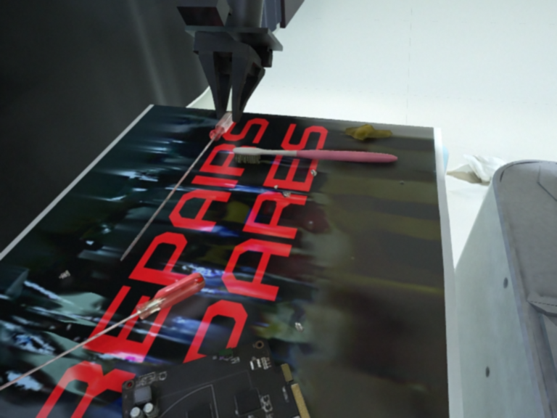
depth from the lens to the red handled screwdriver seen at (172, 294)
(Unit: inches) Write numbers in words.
Twelve inches.
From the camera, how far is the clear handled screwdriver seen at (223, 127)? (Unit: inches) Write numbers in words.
Eighteen inches.
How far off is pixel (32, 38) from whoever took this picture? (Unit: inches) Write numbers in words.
Eighteen inches.
